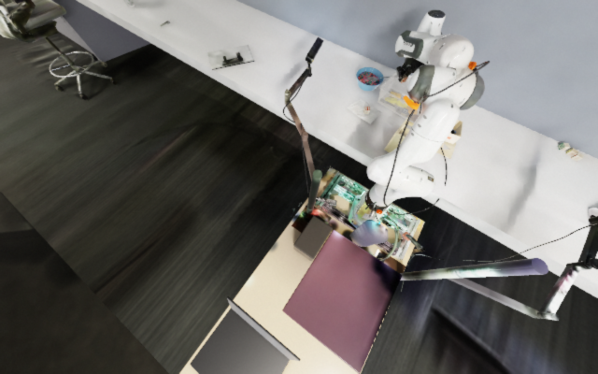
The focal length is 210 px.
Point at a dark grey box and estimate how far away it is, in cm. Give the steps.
Pixel: (306, 242)
Opposite edges: (301, 254), (323, 221)
Size in the image = √((323 - 301)² + (254 - 221)²) = 40 px
Physical size ≈ 18.4 cm
Distance = focal length × physical size / size in the image = 210 × 18.4 / 40 = 96.6 cm
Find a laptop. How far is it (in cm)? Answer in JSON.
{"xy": [232, 338], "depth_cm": 86.7}
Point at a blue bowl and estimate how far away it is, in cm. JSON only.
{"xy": [377, 73], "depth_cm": 137.9}
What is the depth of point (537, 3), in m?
0.914
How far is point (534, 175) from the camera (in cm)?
113.3
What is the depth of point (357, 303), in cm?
87.8
